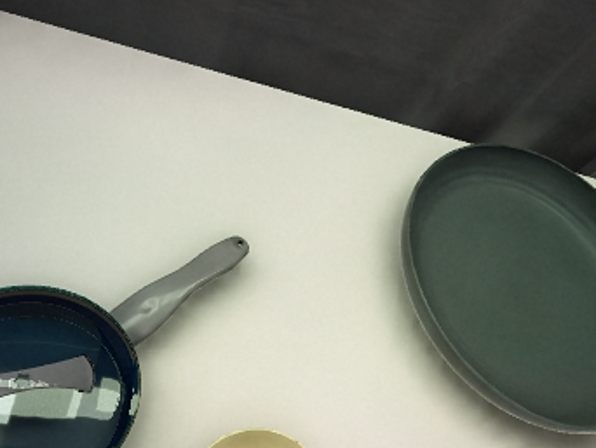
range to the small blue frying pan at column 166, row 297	36.7 cm.
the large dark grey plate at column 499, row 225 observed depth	51.8 cm.
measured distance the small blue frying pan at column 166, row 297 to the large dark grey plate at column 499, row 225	29.7 cm.
